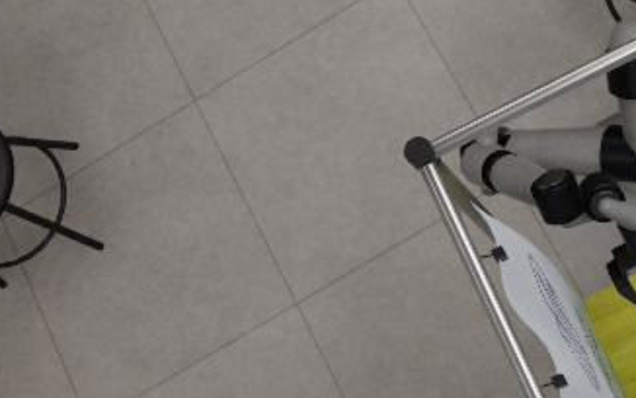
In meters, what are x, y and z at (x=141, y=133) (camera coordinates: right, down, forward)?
(-0.455, -0.169, 3.554)

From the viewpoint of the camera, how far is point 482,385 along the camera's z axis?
10.393 feet

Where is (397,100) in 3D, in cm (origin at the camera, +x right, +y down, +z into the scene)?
(19.4, -24.2, 336.8)

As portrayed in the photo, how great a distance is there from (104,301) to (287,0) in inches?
35.04

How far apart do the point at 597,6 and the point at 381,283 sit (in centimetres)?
84.1

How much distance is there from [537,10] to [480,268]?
1.962m

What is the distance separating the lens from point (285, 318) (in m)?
3.338

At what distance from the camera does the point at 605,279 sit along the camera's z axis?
3.133 m

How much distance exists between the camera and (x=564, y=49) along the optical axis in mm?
3269

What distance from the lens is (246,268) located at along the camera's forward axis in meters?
3.394

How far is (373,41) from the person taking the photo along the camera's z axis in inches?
134.55

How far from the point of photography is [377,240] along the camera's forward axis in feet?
10.861

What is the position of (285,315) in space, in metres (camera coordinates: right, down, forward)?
(-0.077, 0.278, 3.340)

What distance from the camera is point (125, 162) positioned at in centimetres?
355.0

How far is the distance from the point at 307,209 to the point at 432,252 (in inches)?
13.10

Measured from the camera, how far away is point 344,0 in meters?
3.464
